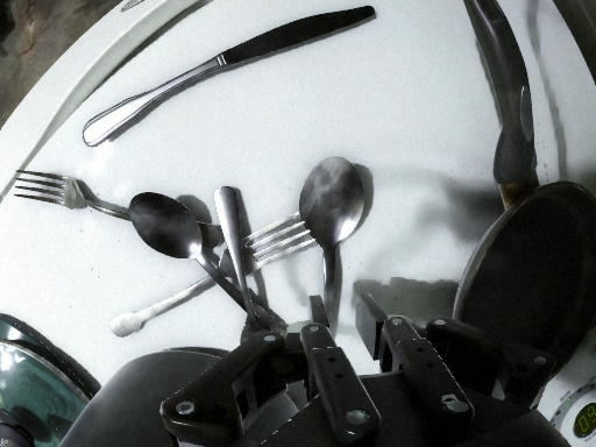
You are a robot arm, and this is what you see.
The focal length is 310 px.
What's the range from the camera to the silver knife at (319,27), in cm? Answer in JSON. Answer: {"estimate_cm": 17.6}
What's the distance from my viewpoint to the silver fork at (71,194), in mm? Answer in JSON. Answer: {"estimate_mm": 182}
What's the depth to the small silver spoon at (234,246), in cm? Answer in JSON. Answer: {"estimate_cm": 19.1}
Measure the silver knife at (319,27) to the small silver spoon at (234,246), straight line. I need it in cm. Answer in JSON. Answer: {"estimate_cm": 15.7}
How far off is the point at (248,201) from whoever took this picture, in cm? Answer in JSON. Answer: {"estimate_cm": 19.9}
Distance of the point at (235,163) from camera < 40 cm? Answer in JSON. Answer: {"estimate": true}
